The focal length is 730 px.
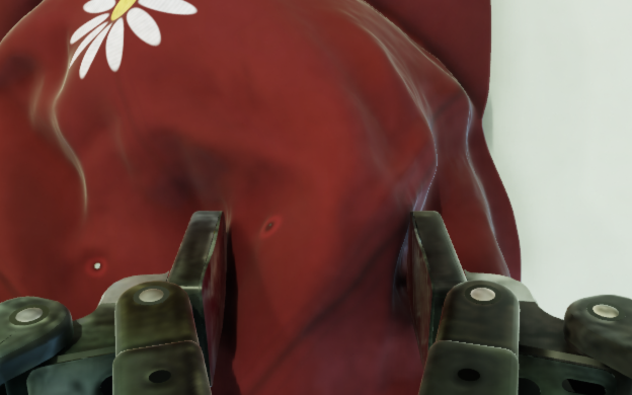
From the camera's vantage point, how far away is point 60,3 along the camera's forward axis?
8.36 inches

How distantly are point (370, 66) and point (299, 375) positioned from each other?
76mm

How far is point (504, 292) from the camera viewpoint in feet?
0.395

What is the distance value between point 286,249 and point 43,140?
0.105 meters

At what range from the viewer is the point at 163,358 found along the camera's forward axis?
96 mm

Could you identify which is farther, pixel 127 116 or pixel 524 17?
pixel 524 17

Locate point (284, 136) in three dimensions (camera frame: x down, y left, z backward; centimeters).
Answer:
(-1.4, 0.7, -16.1)

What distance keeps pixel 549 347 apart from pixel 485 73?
12.7cm

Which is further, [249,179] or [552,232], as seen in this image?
[552,232]

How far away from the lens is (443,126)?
8.04 inches

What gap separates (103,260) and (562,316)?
0.168m

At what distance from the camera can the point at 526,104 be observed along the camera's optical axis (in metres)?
0.256

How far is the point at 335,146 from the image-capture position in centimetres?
15.3

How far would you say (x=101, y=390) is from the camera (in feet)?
0.387

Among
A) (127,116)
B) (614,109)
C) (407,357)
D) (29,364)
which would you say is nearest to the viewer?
(29,364)

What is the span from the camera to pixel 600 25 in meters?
0.246

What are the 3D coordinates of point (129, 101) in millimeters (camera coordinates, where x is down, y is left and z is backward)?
(-23, 45, -177)

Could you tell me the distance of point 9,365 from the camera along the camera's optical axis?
10.7 centimetres

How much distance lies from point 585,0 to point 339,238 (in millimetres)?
155

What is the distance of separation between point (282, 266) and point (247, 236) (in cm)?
1.8

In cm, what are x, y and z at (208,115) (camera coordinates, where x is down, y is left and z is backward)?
(-1.9, 2.5, -16.8)

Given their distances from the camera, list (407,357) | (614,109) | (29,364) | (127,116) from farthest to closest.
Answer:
(614,109) → (127,116) → (407,357) → (29,364)

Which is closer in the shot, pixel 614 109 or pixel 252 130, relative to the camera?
pixel 252 130
